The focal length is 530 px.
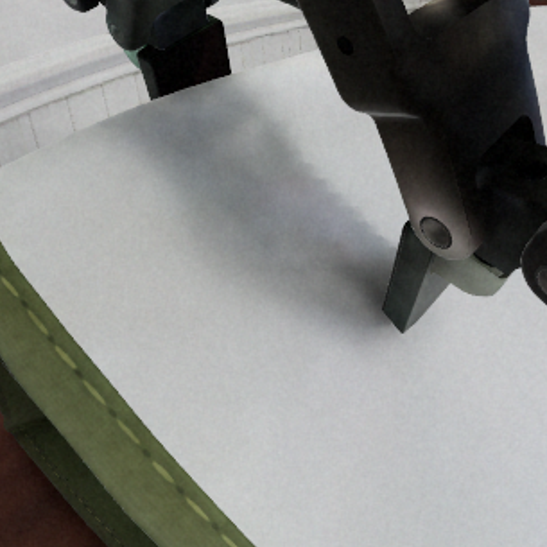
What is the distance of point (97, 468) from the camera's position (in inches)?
2.58

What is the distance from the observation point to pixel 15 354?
0.225ft

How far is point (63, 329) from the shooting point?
2.95 inches

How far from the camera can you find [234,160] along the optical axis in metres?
0.110

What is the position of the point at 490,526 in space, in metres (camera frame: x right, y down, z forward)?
(0.047, 0.053, 0.096)

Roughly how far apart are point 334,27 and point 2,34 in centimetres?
54.0

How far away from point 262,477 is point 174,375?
21mm

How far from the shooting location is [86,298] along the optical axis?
0.080 metres

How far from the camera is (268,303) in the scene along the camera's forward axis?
96 millimetres

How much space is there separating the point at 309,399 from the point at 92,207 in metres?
0.051

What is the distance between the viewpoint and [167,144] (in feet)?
0.337

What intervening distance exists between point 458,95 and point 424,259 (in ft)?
0.104

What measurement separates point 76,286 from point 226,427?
33 millimetres

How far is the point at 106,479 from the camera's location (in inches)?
2.57

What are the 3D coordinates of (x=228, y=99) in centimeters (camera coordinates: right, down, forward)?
(-1.0, -4.0, 11.5)

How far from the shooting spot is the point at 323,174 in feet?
0.405

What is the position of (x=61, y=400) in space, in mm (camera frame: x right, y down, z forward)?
(-30, 17, 68)
